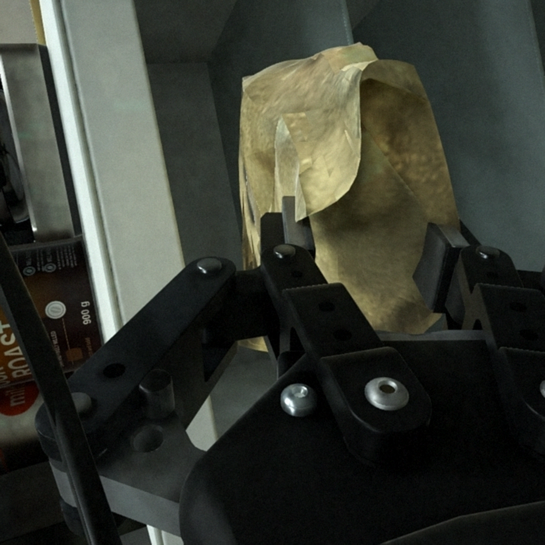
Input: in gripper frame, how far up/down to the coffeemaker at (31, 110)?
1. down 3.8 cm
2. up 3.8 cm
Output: 1. down 3.8 cm
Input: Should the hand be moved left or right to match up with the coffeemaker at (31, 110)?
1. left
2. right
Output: 1. left
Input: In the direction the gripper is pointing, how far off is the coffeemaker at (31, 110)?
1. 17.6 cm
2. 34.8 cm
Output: 2. 34.8 cm
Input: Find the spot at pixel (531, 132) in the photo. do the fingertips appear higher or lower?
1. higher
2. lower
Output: 2. lower
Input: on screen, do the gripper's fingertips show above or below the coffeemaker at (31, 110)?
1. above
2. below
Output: 2. below
